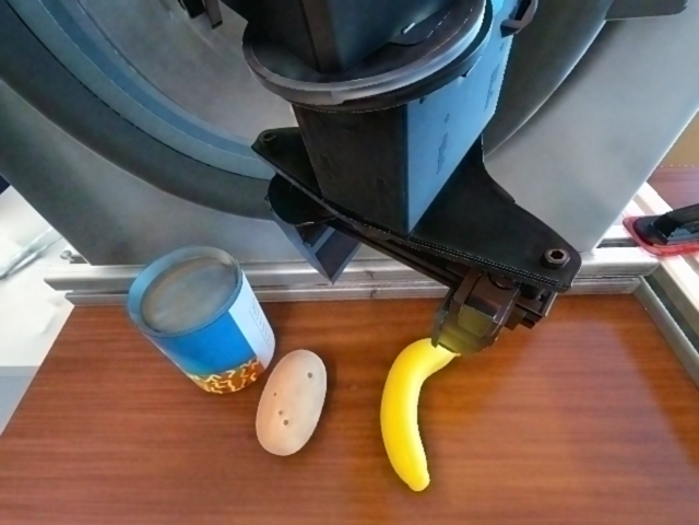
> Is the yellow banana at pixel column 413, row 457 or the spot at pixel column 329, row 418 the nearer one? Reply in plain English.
It looks like the yellow banana at pixel column 413, row 457 is nearer.
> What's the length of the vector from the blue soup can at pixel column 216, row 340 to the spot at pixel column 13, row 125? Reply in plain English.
approx 151 millimeters
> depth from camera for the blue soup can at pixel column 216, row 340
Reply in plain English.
188 millimeters or so.
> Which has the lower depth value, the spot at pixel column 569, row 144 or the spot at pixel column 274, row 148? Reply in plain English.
The spot at pixel column 274, row 148 is nearer the lens.
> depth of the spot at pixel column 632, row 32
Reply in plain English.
It's about 140 millimeters away.
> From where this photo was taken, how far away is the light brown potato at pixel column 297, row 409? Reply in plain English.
The camera is 187 millimeters from the light brown potato at pixel column 297, row 409.
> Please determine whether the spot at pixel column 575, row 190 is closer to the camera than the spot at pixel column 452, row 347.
no
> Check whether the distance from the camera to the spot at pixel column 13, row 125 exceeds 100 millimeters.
yes
